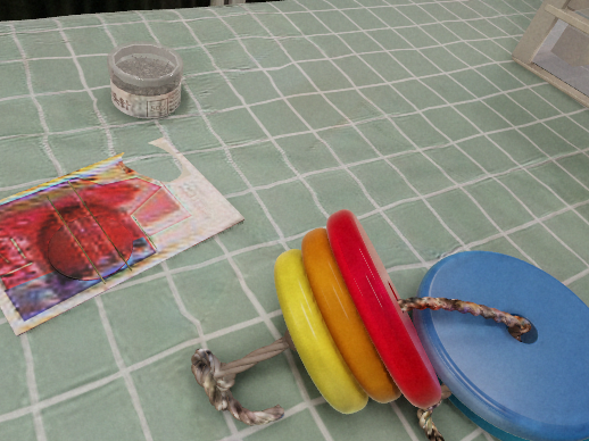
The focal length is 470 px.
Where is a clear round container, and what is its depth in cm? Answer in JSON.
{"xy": [154, 99], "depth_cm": 34.4}
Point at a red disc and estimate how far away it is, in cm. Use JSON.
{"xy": [378, 291], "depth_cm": 18.2}
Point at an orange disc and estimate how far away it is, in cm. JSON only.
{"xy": [332, 296], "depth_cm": 18.9}
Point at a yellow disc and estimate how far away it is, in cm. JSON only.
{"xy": [291, 269], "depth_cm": 20.0}
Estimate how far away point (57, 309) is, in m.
0.24
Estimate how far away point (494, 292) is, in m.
0.26
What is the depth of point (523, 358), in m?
0.23
